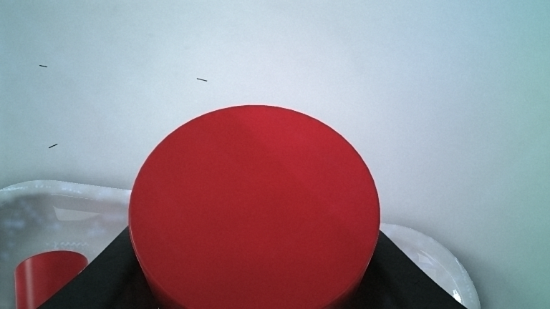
Checking: how far is point <118, 308> from my camera right now? Around 89 mm
What's the range from the camera to point <257, 4>? Around 301 mm
Tell me the distance between the camera and point <372, 20>. Around 297 mm
Point <246, 303> is how far from the camera? Around 87 mm
distance from camera to point <120, 142>? Around 243 mm
How far is it from point <257, 4> over to point <41, 32>? Around 114 mm
